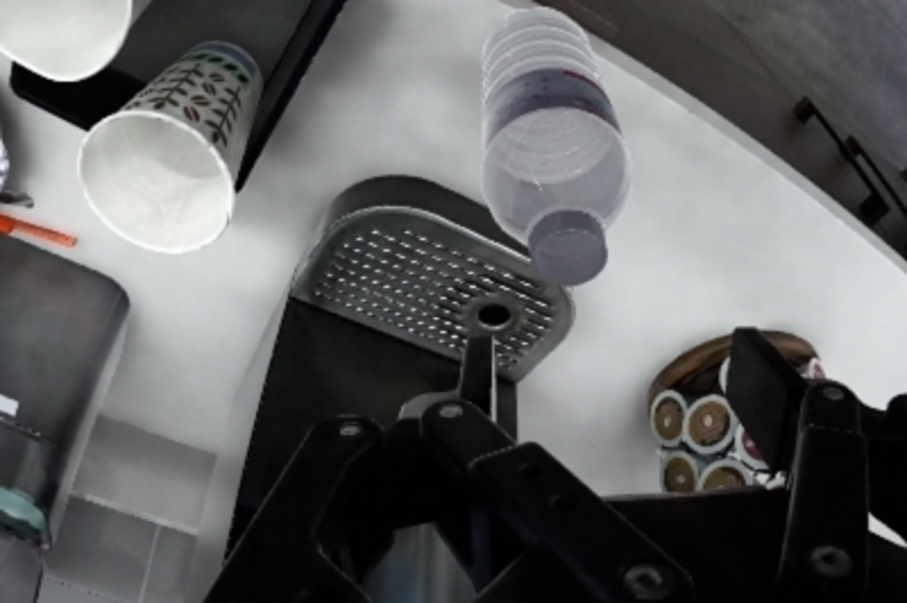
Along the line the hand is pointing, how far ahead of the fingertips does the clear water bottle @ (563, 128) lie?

Something like 3.6 inches.

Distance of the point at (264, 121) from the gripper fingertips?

10.6 inches.

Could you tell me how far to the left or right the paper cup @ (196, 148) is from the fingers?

Best guess: 8.5 inches to the left.

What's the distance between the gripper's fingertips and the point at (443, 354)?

It's 13.6 inches.

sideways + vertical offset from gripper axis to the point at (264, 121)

Move 6.4 inches to the left and 1.9 inches up.

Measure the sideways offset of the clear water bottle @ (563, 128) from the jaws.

Around 0.2 inches to the left.

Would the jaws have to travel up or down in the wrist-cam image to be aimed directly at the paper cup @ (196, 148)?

The answer is up.

